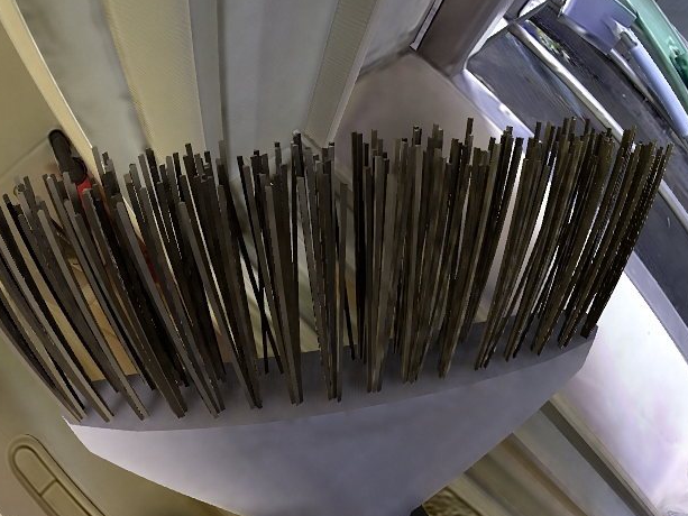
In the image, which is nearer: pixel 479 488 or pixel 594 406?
pixel 479 488

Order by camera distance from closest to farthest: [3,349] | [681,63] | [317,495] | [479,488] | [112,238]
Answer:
[112,238] < [317,495] < [479,488] < [3,349] < [681,63]

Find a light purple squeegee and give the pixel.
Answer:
(593,14)

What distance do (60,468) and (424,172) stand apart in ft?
1.161

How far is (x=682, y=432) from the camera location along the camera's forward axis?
24.5 cm

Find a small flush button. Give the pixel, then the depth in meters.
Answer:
(38, 469), 0.241 meters

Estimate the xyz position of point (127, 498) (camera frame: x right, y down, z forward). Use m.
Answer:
(-0.164, 0.184, 0.256)

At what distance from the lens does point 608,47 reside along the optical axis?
34.2 centimetres

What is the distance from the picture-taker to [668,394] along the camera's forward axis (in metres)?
0.250

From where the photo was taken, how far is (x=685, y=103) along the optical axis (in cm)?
35.1

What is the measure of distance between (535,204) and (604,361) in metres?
0.271

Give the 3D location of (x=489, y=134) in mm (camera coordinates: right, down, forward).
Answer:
(101, -85, 270)

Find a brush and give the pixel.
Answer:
(379, 405)

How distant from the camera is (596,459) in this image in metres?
0.195

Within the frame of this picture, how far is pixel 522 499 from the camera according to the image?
0.183m

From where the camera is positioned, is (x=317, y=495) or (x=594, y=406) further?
(x=594, y=406)

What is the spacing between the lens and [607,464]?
192mm

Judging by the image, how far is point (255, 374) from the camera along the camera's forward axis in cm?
4.3

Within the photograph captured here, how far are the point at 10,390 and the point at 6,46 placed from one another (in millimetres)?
374

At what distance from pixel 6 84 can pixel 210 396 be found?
56.2cm
